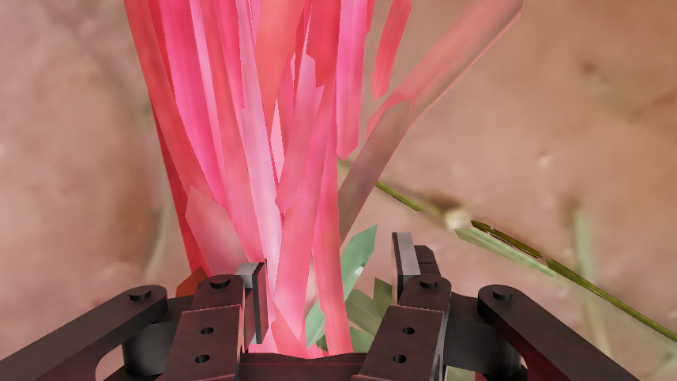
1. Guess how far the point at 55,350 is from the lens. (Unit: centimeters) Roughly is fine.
10cm
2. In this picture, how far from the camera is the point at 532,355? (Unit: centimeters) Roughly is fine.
9cm
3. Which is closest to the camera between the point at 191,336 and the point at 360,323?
the point at 191,336
